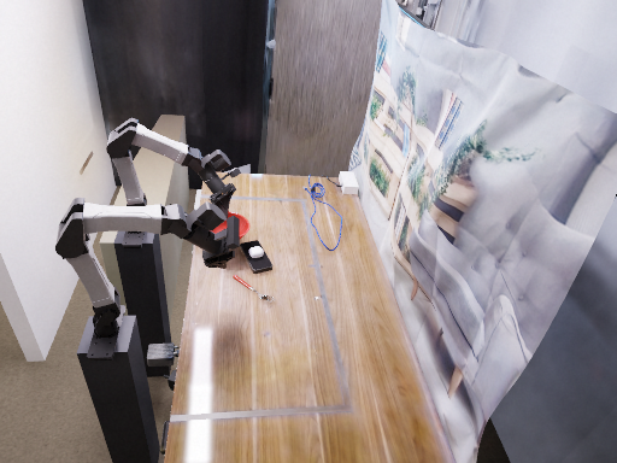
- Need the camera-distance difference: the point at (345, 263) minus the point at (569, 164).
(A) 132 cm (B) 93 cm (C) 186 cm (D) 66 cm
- B
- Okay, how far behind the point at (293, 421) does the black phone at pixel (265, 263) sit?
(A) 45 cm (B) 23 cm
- A
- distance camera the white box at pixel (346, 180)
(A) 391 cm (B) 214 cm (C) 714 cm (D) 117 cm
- B
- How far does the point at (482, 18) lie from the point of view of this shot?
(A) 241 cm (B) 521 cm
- A
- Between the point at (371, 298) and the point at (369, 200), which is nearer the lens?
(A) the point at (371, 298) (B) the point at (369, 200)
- A
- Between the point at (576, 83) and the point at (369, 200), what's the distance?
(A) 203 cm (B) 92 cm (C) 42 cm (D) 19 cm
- B
